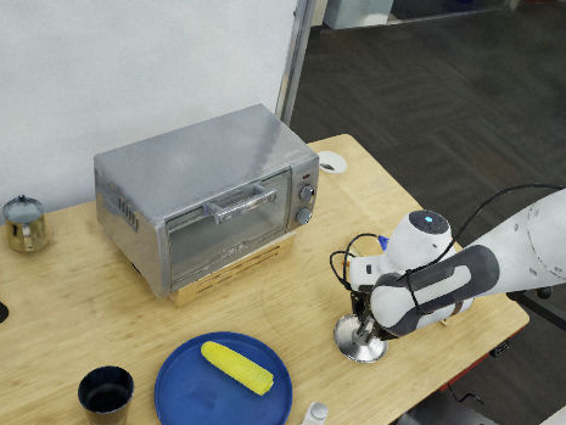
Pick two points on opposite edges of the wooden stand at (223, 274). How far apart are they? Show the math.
True size: about 30.2 cm
Endpoints: (170, 301), (294, 239)
Apparent size = sqrt((294 - 170)^2 + (301 - 239)^2) = 139 px
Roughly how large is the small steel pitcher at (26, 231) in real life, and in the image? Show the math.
True size: about 11.8 cm
Endpoints: (19, 195), (31, 253)
Apparent size = sqrt((31 - 19)^2 + (253 - 195)^2) = 59 px
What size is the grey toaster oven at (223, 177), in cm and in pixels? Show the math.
True size: about 42.2 cm
Endpoints: (108, 237), (299, 138)
Apparent size = sqrt((299 - 108)^2 + (237 - 138)^2) = 215 px
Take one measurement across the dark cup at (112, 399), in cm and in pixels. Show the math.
True size: about 8.1 cm
Endpoints: (82, 410), (133, 393)
Apparent size = sqrt((133 - 82)^2 + (410 - 393)^2) = 54 px
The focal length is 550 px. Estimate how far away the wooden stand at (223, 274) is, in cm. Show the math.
Distance = focal length * true size / apparent size = 550 * 30.2 / 139 = 119.5 cm
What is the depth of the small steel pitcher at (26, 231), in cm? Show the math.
Distance = focal length * true size / apparent size = 550 * 11.8 / 59 = 110.0 cm
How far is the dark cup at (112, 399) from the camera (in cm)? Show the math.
Distance = focal length * true size / apparent size = 550 * 8.1 / 54 = 82.5 cm
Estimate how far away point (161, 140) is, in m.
1.04
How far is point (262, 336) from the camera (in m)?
1.11
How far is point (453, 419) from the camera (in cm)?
121.9
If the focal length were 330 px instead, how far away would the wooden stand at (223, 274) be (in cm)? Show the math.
Distance = focal length * true size / apparent size = 330 * 30.2 / 139 = 71.7 cm
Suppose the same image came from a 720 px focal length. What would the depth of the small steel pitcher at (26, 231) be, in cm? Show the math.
Distance = focal length * true size / apparent size = 720 * 11.8 / 59 = 144.0 cm
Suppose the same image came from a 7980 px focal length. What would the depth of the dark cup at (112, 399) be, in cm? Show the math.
Distance = focal length * true size / apparent size = 7980 * 8.1 / 54 = 1197.0 cm
